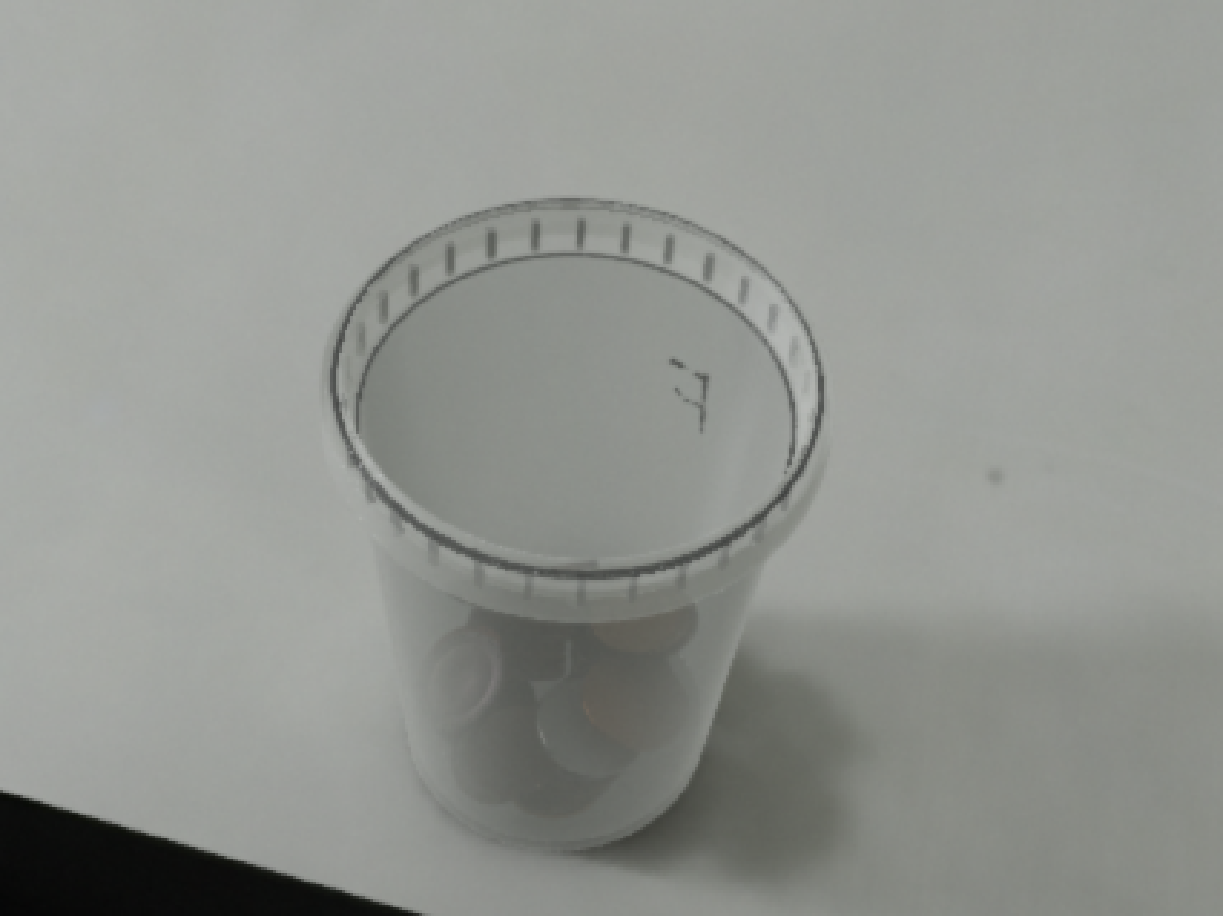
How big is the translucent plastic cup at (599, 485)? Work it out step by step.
Real size ≈ 14.3 cm
Edges: (517, 204), (686, 783)
Size in pixels = sqrt((686 - 517)^2 + (783 - 204)^2) = 603 px
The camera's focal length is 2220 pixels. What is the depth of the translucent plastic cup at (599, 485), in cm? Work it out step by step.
Depth = focal length * real size / size in pixels = 2220 * 14.3 / 603 = 52.6 cm
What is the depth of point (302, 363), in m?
0.616
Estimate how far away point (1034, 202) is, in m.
0.689
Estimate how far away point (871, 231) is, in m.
0.673
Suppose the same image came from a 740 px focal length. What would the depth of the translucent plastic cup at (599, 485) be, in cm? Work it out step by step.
Depth = focal length * real size / size in pixels = 740 * 14.3 / 603 = 17.5 cm
